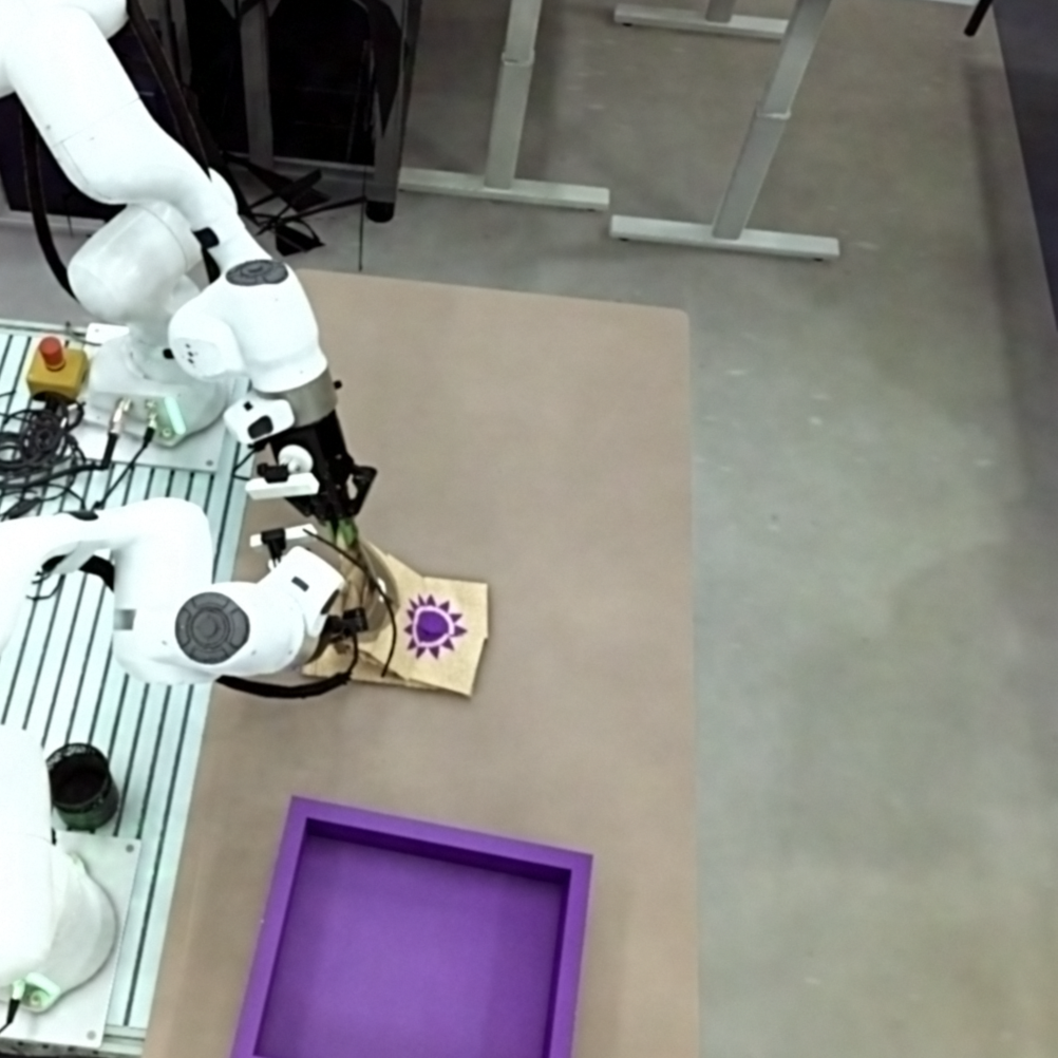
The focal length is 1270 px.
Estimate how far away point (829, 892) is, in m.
2.360
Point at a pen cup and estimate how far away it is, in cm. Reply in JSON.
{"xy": [84, 789], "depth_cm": 165.4}
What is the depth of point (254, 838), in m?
1.494
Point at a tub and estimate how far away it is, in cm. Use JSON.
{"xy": [365, 1014], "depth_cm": 139.7}
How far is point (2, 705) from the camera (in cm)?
171.0
